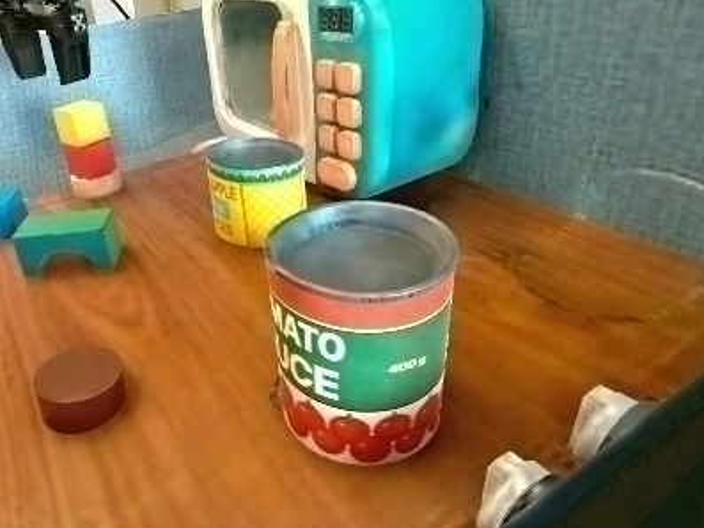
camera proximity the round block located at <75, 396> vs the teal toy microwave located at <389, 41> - The round block.
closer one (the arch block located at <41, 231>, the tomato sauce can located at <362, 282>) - The tomato sauce can.
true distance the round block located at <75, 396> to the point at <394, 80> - 0.25 meters.
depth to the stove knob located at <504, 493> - 0.18 meters.
